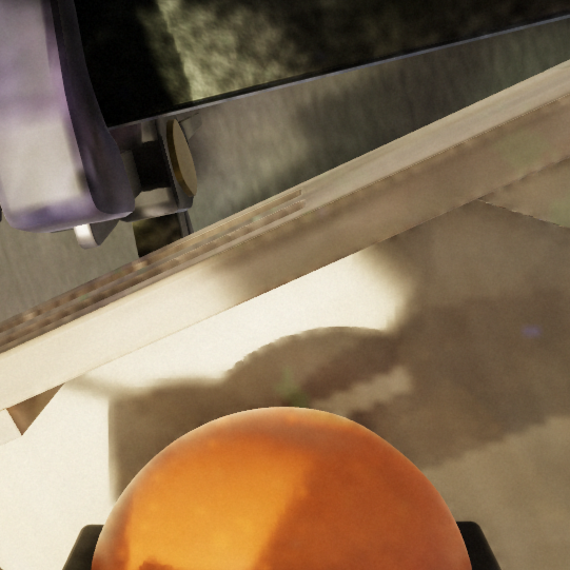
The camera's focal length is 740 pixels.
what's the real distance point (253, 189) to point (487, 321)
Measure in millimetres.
1075 millimeters
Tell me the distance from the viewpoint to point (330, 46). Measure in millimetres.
199 millimeters
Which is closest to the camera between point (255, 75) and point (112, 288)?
Point (112, 288)
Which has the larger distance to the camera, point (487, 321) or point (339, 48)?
Point (339, 48)
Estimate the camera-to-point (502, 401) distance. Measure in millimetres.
176 millimeters
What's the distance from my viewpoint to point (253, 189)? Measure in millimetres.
1229 millimeters
